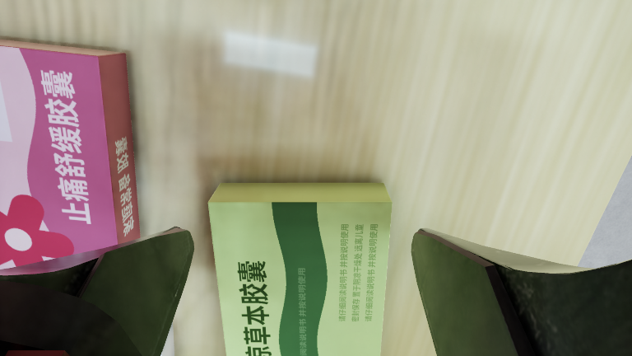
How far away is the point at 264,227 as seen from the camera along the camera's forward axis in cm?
14.8

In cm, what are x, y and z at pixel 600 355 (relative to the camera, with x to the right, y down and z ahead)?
(4.0, 2.5, 5.2)

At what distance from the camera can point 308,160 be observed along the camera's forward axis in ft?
0.52

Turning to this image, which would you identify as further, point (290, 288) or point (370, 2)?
point (290, 288)

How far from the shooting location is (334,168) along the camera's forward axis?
16.0 centimetres

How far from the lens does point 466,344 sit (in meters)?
0.09

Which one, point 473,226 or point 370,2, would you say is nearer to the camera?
point 370,2

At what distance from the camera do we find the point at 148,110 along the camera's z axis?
15.2cm

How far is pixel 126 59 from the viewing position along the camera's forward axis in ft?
0.47

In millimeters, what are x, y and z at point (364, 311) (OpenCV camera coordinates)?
(21, 58, 163)

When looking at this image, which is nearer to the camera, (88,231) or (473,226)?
(88,231)

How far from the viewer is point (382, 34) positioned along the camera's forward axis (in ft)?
0.46

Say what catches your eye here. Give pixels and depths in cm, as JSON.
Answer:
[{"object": "green pill box", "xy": [337, 238], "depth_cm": 15.0}]

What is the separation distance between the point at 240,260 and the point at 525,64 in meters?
0.14

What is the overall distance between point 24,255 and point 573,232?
0.781 ft

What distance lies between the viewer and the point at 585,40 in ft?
0.46

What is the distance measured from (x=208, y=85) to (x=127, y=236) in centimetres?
7.3

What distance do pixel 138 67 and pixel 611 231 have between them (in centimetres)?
124.1
